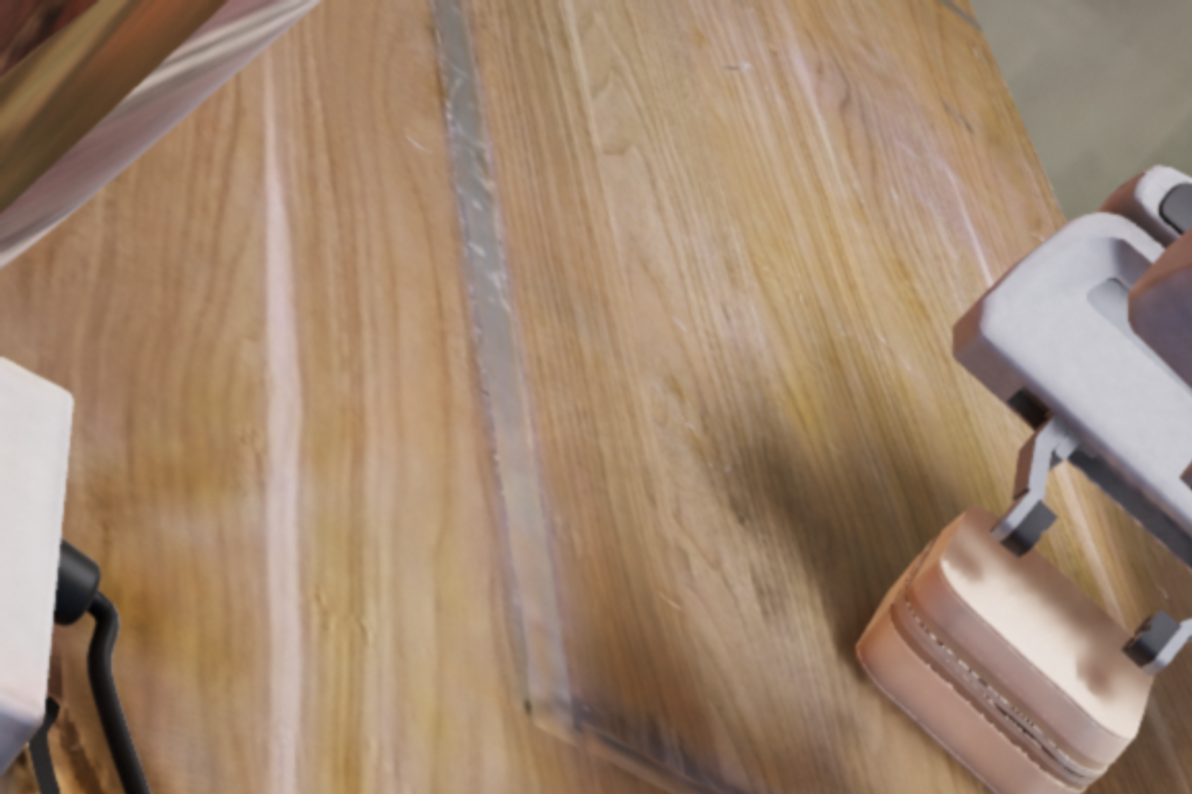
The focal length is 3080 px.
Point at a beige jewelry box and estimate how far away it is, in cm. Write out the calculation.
Position in the image: (1001, 625)
Edges: (905, 572), (1113, 761)
Apparent span = √((1113 - 905)² + (761 - 572)²) = 281 px
Real span ≈ 10.5 cm
Depth = focal length × real span / apparent span = 3080 × 10.5 / 281 = 115.1 cm
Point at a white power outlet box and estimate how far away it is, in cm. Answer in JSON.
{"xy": [36, 413], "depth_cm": 78.4}
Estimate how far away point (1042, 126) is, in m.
2.32
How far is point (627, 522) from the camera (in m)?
1.10
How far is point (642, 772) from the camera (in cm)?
97.1
